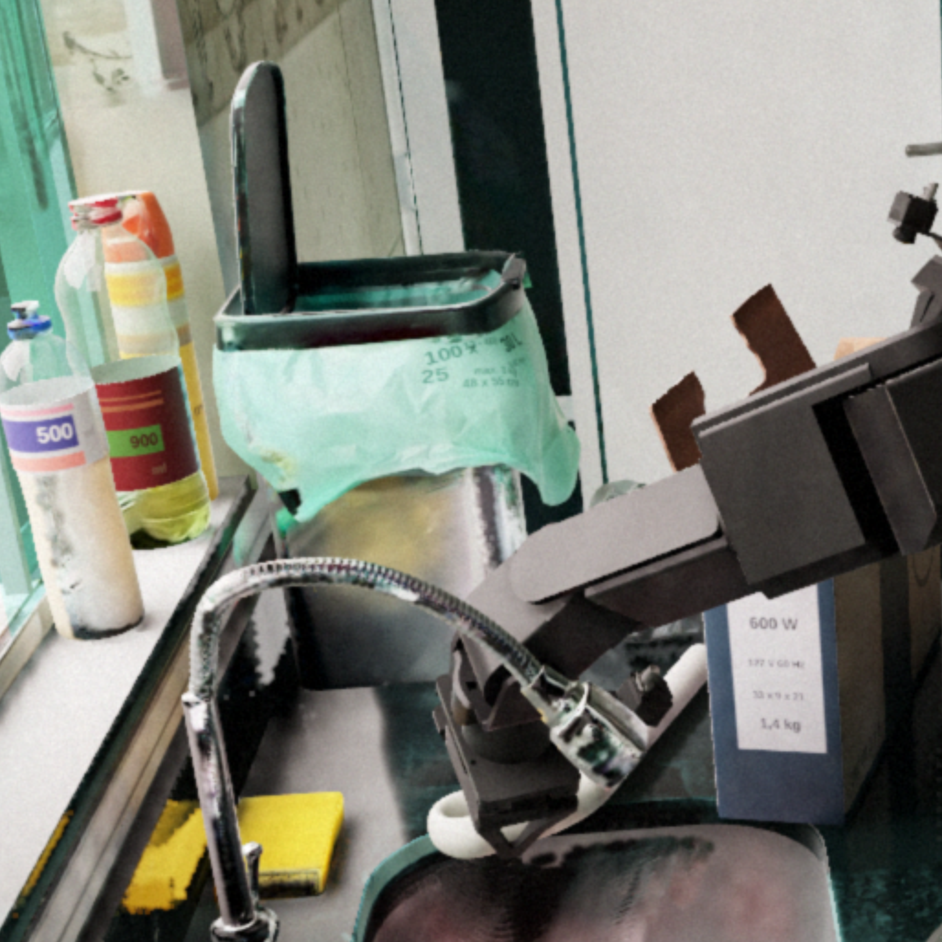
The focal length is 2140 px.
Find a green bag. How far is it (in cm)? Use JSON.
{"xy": [466, 391], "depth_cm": 157.5}
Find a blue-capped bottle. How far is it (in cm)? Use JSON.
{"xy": [76, 567], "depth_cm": 141.5}
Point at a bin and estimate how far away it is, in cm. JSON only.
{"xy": [244, 323], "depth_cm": 156.1}
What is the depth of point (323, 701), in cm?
167.7
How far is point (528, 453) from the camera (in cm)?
163.2
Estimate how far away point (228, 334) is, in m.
1.567
